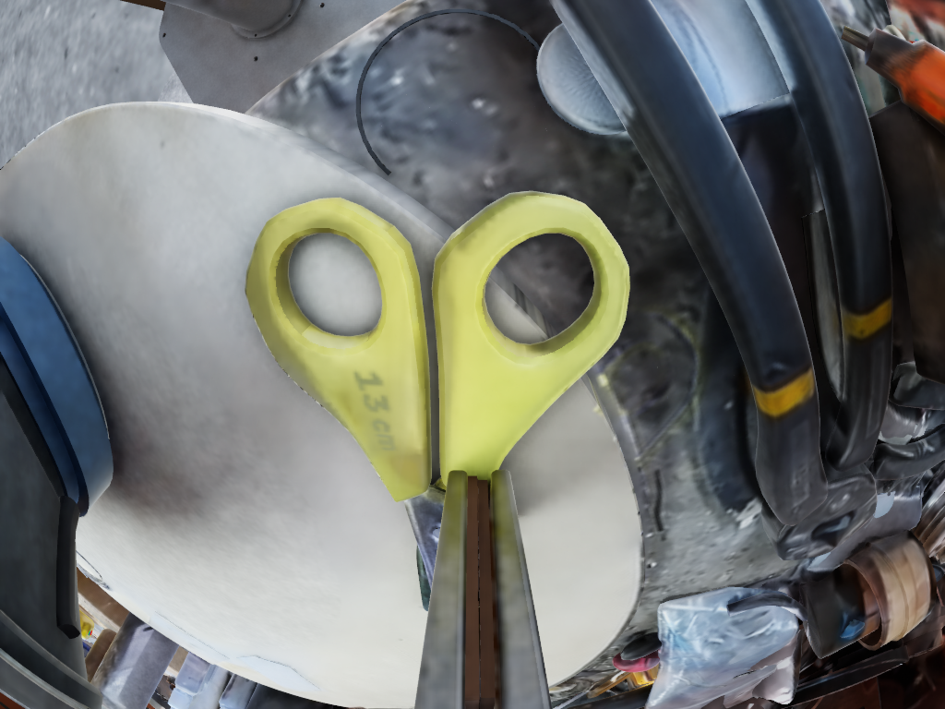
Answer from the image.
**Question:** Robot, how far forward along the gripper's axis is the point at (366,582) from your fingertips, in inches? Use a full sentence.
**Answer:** Along the tool axis, the point at (366,582) sits beyond the tool tip by 0.4in.

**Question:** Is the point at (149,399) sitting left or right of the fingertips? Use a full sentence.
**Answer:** The side of the gripper that the point at (149,399) is on is the left.

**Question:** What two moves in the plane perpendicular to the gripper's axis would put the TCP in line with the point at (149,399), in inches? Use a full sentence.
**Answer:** The sideways and vertical offset from the gripper's axis to the point at (149,399) is 3.6in to the left and 0.8in up.

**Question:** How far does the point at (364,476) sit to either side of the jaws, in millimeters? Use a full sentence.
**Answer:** The lateral shift required before the jaws line up with the point at (364,476) is 28mm to the left.

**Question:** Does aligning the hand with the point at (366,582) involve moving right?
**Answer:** No.

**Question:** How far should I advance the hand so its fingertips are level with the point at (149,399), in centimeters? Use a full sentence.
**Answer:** The fingertips would draw even with the point at (149,399) after a forward move of 1.2cm.

